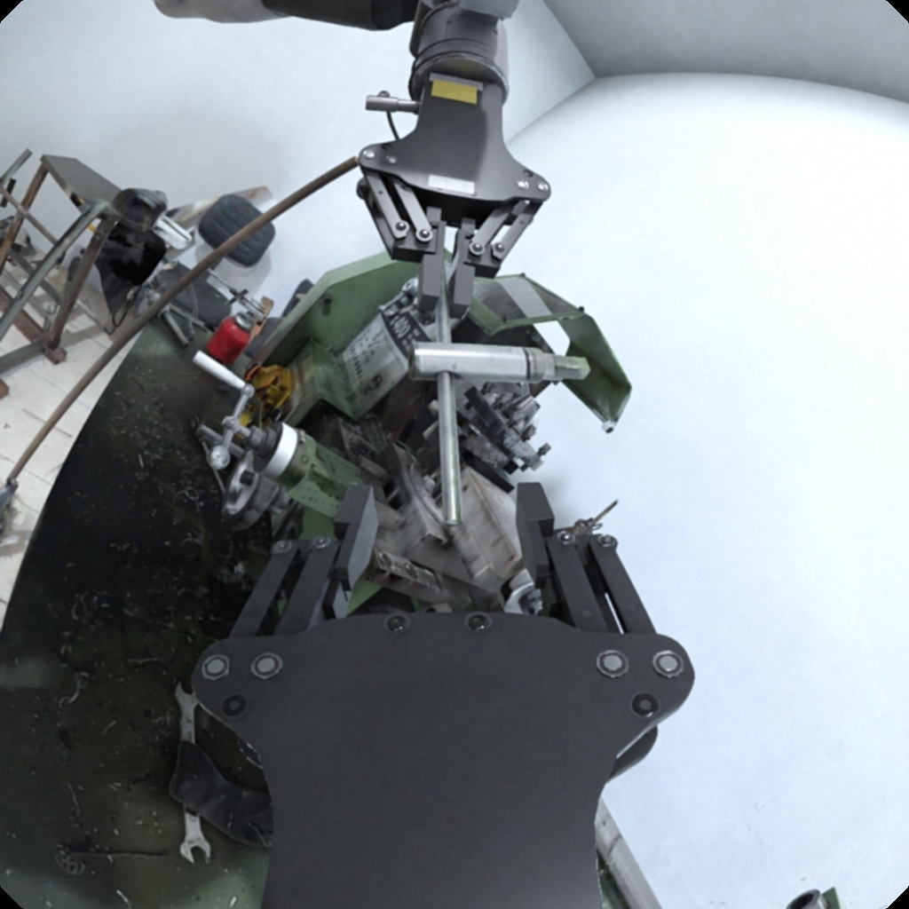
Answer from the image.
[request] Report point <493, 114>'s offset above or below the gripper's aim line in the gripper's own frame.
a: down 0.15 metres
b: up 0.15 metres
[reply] b
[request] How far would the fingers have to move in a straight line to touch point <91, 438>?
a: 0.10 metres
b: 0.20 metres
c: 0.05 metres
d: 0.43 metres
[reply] d
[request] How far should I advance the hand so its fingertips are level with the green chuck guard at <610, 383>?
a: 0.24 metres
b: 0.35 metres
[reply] b
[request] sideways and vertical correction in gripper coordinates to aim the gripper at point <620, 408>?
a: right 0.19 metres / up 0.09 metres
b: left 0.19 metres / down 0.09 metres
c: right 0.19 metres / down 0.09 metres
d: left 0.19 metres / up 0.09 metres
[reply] c
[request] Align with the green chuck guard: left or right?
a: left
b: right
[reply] b
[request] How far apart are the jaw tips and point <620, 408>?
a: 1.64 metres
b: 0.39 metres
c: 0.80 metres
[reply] b
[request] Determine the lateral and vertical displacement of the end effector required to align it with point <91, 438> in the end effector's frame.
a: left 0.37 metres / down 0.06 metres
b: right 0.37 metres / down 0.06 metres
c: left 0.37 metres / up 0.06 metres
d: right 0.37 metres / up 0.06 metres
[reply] a
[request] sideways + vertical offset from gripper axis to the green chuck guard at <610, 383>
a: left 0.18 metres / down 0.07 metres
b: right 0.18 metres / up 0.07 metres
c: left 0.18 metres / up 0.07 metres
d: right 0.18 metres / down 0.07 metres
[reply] d
